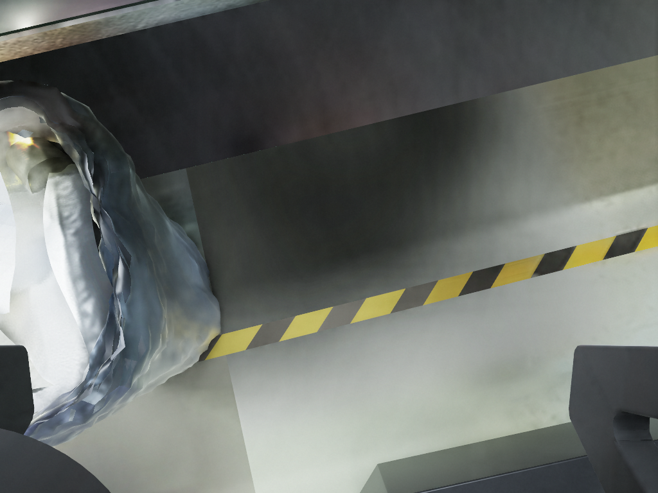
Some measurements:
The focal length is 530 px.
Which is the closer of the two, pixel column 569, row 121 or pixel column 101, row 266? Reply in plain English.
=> Of pixel column 569, row 121 and pixel column 101, row 266, the camera is closer to pixel column 101, row 266.
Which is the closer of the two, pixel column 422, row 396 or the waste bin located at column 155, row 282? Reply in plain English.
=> Of pixel column 422, row 396 and the waste bin located at column 155, row 282, the camera is closer to the waste bin located at column 155, row 282.
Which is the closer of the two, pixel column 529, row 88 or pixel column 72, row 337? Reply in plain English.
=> Of pixel column 529, row 88 and pixel column 72, row 337, the camera is closer to pixel column 72, row 337.
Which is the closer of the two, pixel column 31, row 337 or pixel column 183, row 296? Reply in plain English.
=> Of pixel column 31, row 337 and pixel column 183, row 296, the camera is closer to pixel column 31, row 337.
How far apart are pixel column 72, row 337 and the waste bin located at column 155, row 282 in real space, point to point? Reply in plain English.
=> Measured in 3D, the distance from pixel column 72, row 337 to the waste bin located at column 155, row 282 is 0.094m.
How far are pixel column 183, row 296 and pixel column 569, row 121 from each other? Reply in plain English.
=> Between pixel column 183, row 296 and pixel column 569, row 121, the distance is 0.882m.
